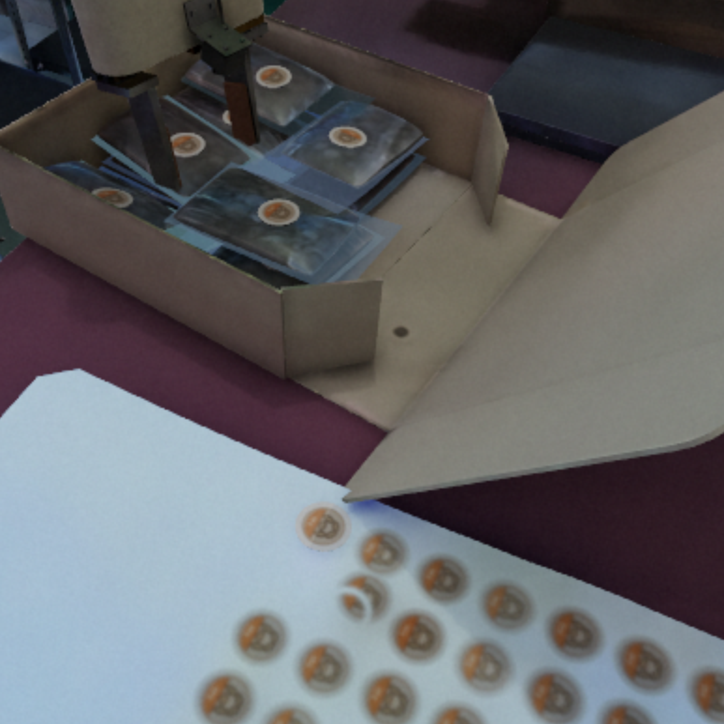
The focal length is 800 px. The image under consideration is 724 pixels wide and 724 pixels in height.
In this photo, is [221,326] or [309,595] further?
[221,326]

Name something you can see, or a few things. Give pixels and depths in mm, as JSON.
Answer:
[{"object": "snack bag", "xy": [326, 148], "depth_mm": 721}]

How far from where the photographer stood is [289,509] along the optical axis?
488 millimetres

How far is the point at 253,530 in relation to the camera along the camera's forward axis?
18.76 inches

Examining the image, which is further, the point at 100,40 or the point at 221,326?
the point at 221,326

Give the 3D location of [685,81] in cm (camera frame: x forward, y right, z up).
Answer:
(88.1, 34.3, 29.8)

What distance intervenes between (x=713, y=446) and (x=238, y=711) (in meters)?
0.387

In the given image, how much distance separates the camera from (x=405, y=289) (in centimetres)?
67.7

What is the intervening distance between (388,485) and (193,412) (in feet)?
0.602

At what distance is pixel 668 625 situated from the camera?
1.478 feet

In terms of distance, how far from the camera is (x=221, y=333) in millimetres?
615

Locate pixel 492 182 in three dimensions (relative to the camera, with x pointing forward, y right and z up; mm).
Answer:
(712, 114, 157)

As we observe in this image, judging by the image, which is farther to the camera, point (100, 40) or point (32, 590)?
point (100, 40)

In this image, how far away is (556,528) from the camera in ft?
1.757

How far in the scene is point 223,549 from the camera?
467 mm

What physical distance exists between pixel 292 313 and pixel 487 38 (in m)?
0.591

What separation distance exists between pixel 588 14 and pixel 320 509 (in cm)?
78.5

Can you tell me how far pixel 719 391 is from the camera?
0.333m
